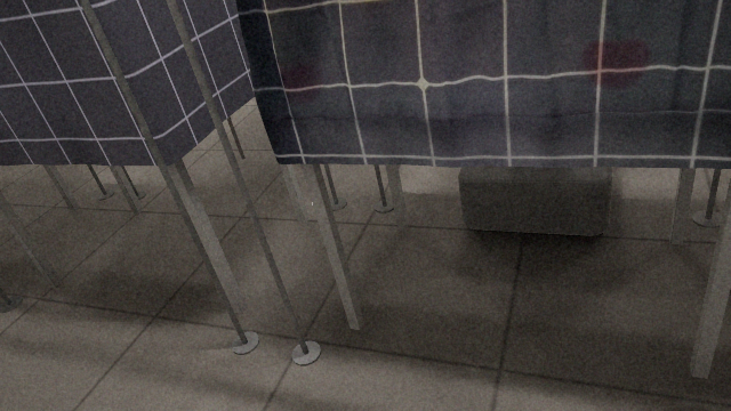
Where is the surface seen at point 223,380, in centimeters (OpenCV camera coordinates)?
(-42.3, 52.1, 155.5)

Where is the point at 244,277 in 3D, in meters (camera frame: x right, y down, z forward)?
(-0.448, 0.269, 1.944)

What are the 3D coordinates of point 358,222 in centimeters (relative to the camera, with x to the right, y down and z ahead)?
(-3.0, 6.7, 210.1)

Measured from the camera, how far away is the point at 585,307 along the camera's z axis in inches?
59.67

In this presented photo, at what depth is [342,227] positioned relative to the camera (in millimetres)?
2090

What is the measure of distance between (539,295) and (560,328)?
0.457ft

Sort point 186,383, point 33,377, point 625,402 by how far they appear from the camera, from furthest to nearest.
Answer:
point 33,377 → point 186,383 → point 625,402

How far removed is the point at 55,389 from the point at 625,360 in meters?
1.693

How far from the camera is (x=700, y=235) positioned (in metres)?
1.664

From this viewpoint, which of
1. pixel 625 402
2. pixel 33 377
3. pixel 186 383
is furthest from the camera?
pixel 33 377

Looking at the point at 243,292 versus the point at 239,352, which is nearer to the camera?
the point at 239,352

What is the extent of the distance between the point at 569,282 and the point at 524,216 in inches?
9.96

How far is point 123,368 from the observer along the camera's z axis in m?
1.680

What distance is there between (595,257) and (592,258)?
0.040 ft

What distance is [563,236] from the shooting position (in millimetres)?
1787

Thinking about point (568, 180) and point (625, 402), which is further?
point (568, 180)

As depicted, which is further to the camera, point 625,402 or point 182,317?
point 182,317

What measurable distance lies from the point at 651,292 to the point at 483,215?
547mm

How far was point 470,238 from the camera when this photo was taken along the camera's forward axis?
1.880 metres

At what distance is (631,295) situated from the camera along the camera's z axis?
1.521 meters

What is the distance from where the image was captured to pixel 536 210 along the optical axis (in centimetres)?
169.5

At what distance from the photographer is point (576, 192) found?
160.9cm

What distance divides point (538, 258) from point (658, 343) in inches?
17.49
